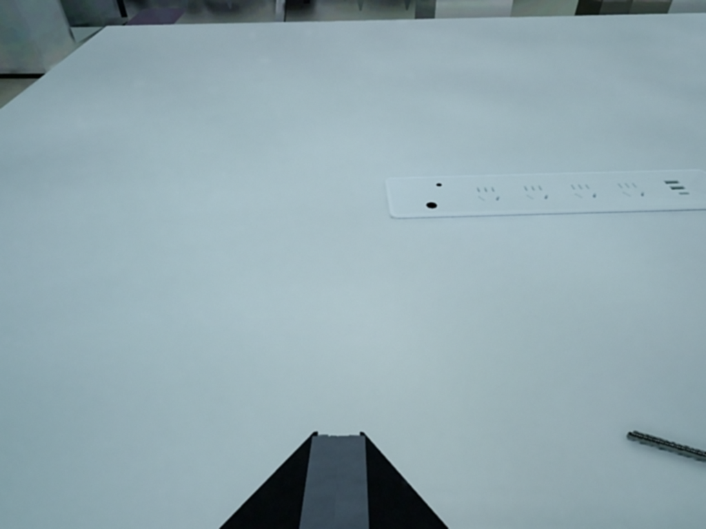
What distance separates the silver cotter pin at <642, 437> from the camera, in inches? 9.5 in.
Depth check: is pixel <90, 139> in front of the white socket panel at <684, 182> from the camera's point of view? No.
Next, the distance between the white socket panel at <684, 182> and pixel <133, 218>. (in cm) 47.7 cm.
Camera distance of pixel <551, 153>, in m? 0.470 m.
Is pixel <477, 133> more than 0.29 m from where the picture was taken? Yes.
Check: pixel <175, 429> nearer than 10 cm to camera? No.
